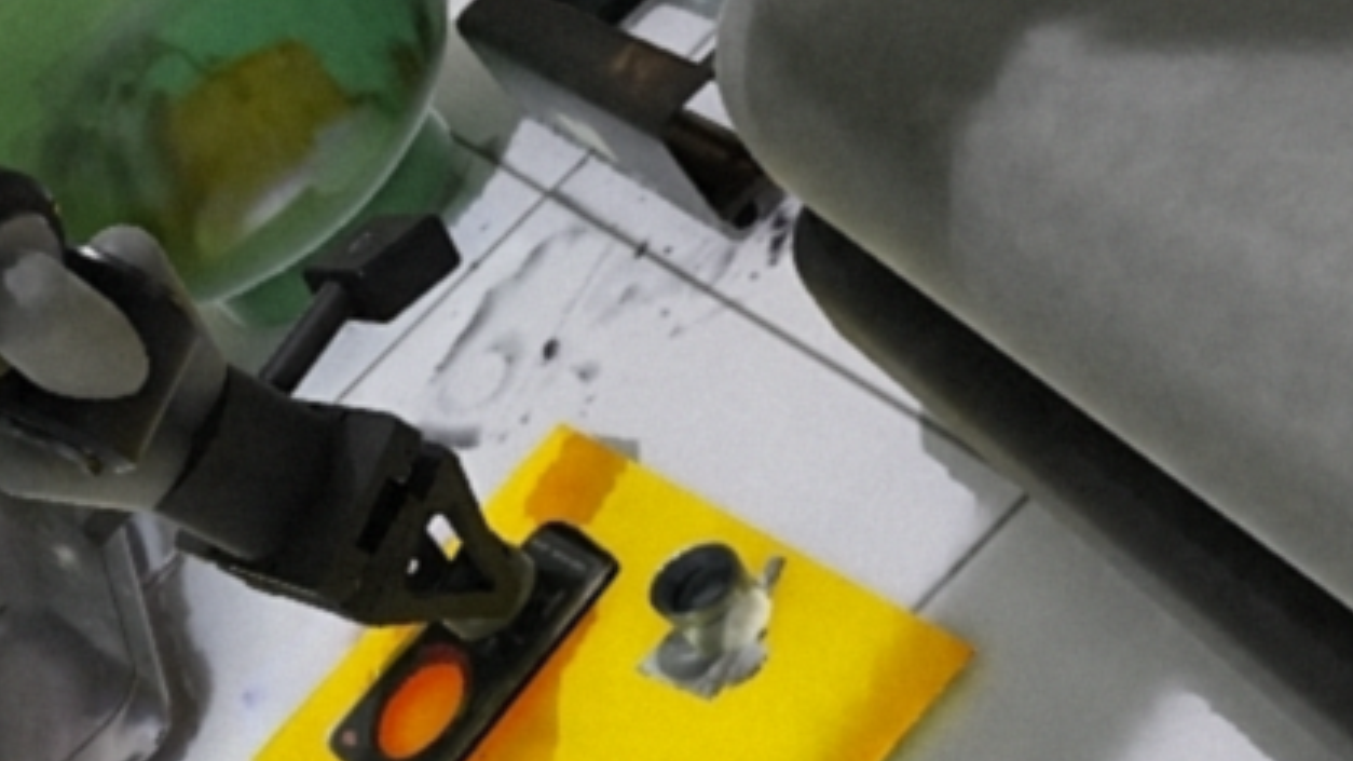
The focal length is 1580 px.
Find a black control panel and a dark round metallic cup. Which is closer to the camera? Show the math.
Black control panel: at (577, 578), depth ≈ 61.8 cm
Dark round metallic cup: at (707, 633), depth ≈ 55.4 cm
Comparison: 55.4 < 61.8
Closer to the camera: dark round metallic cup
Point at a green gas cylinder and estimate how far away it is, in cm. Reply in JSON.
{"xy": [276, 82], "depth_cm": 78.8}
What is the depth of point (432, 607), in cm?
56.2
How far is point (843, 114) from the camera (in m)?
0.382
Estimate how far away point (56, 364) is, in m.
0.423
